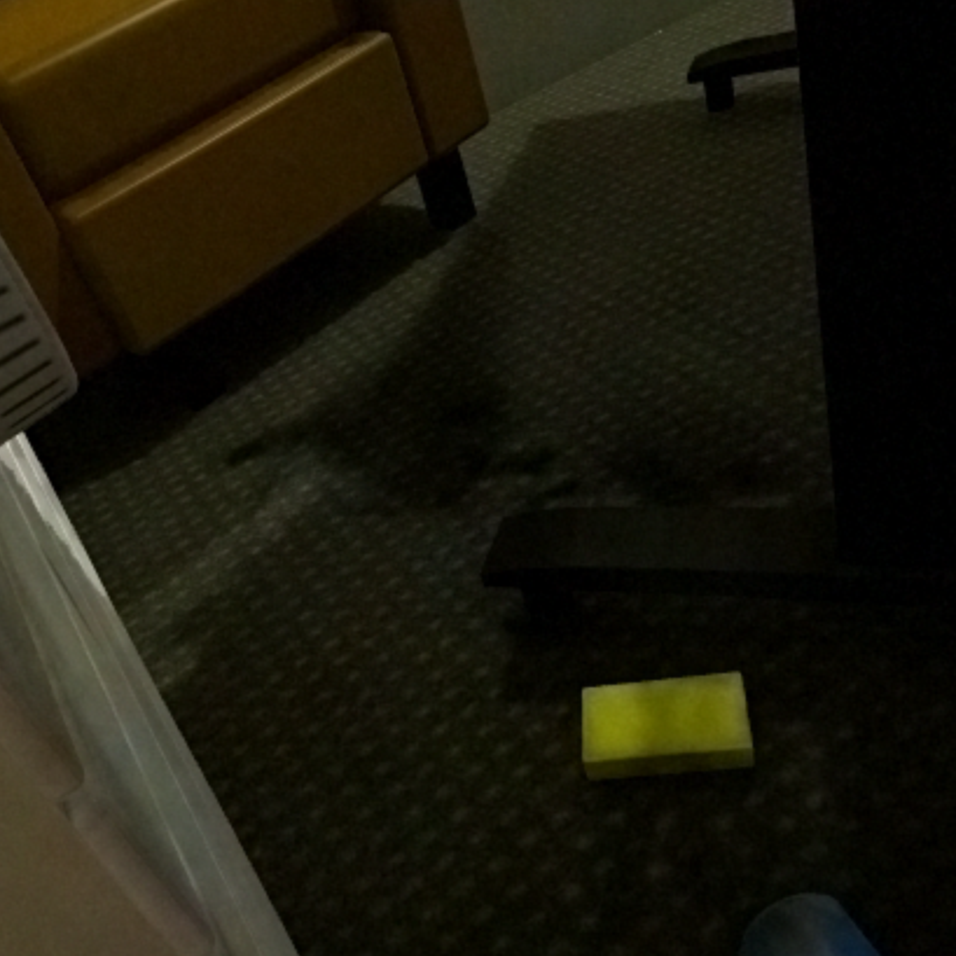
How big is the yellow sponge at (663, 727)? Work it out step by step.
Physical size ≈ 11.3 cm
Edge pixels: (582, 735), (747, 719)
Size in the image = sqrt((747 - 582)^2 + (735 - 719)^2) = 166 px
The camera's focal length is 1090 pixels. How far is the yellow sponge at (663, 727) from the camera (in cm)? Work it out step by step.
Distance = focal length * physical size / size in the image = 1090 * 11.3 / 166 = 74.2 cm
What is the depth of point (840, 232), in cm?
58.9
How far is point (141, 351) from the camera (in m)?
1.227
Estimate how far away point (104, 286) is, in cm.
117.8
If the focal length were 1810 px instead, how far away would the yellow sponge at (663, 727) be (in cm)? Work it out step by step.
Distance = focal length * physical size / size in the image = 1810 * 11.3 / 166 = 123.2 cm
